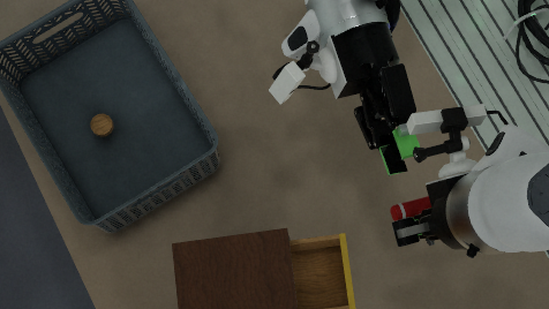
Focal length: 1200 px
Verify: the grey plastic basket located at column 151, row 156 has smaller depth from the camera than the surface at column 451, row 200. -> Nope
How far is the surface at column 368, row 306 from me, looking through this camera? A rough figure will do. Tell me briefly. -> 1.7 meters, roughly.
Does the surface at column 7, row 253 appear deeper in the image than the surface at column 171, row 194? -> Yep
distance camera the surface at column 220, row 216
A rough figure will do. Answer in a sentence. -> The surface at column 220, row 216 sits about 1.7 meters away.
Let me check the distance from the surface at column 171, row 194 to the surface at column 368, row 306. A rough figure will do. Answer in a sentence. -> It's about 0.3 meters.
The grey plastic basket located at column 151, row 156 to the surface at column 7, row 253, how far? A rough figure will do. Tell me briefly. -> Around 1.0 meters.
